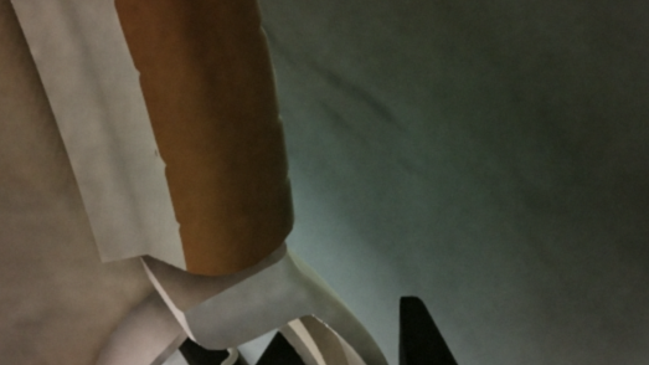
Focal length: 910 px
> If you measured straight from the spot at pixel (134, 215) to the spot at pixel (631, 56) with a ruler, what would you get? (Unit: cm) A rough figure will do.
7
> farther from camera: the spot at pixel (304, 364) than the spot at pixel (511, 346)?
No
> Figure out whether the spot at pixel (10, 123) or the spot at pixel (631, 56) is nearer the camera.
spot at pixel (10, 123)
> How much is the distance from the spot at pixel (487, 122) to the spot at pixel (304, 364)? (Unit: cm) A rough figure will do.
7
